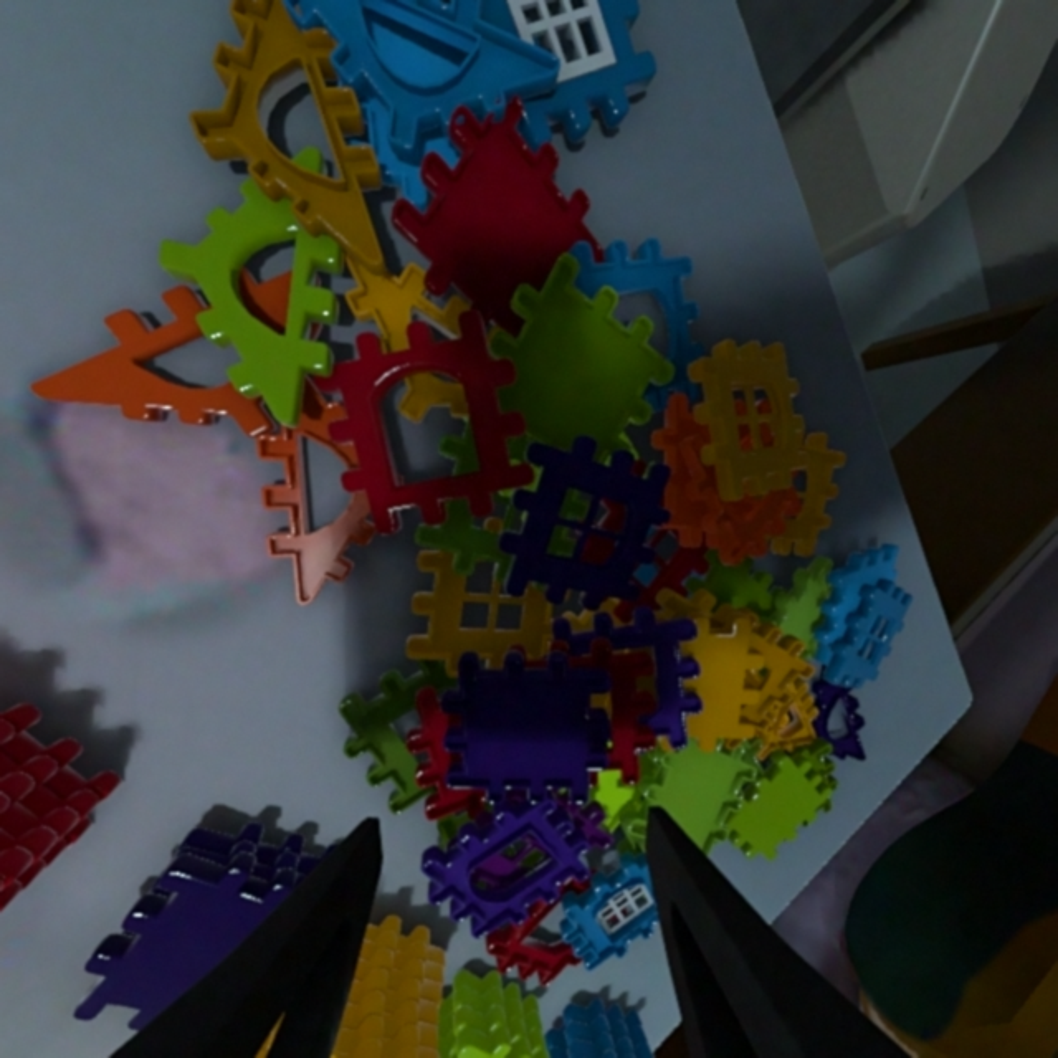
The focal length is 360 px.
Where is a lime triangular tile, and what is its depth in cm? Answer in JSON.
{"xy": [266, 377], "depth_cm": 8.9}
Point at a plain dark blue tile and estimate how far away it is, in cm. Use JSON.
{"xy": [518, 729], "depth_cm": 12.0}
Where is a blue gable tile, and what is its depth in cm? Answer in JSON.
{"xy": [531, 66], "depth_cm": 9.5}
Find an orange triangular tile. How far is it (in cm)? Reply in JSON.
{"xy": [147, 404], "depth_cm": 9.1}
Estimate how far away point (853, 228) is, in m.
0.43
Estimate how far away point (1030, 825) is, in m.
0.23
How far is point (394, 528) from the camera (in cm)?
10.4
